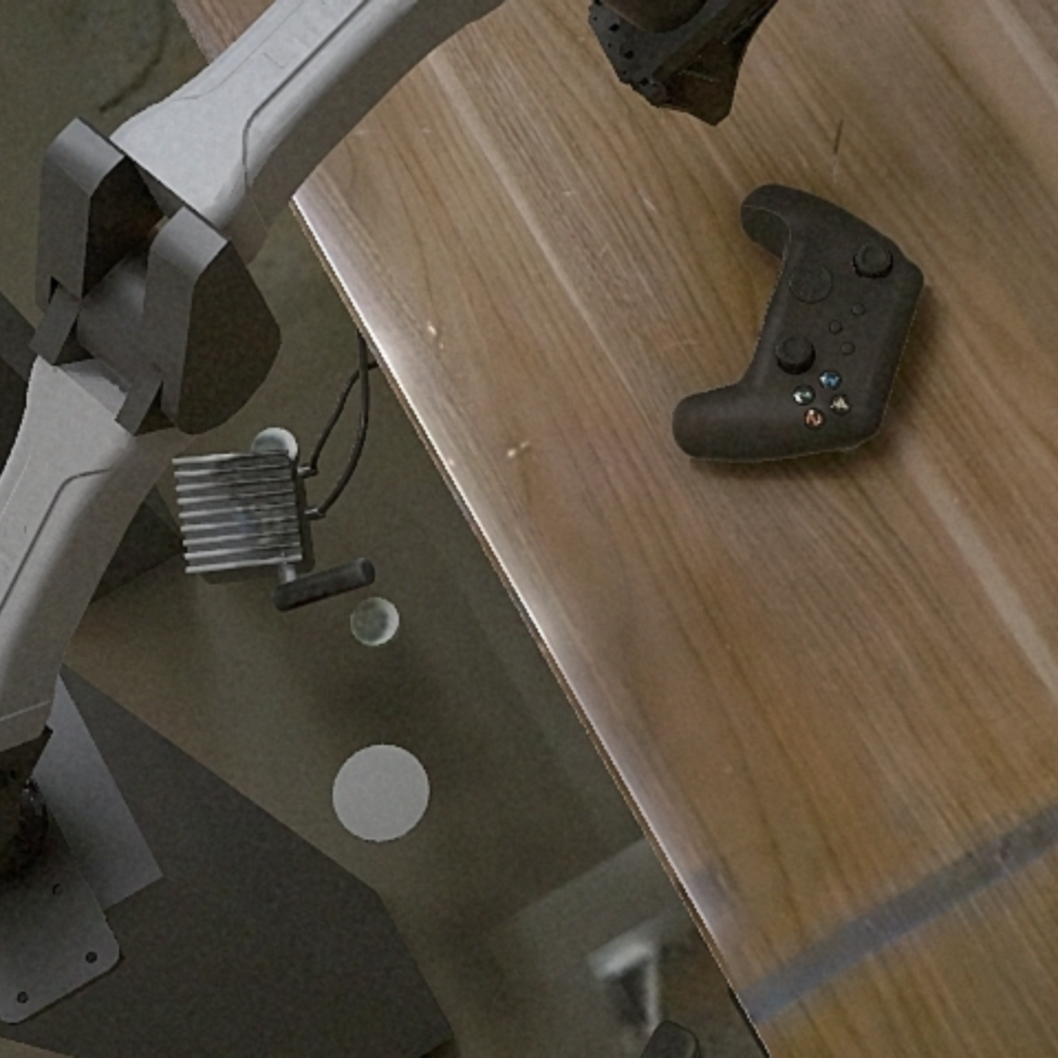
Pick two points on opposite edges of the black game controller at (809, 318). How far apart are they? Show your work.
Actual span ≈ 14.1 cm
Opposite edges: (763, 460), (846, 209)
Apparent span = sqrt((846 - 763)^2 + (460 - 209)^2) = 264 px
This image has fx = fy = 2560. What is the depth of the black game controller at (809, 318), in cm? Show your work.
Depth = focal length * actual span / apparent span = 2560 * 14.1 / 264 = 136.7 cm
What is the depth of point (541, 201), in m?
1.406
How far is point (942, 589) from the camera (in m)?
1.323
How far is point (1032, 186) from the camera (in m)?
1.382
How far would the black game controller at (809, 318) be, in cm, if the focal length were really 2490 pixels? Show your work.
Depth = focal length * actual span / apparent span = 2490 * 14.1 / 264 = 133.0 cm
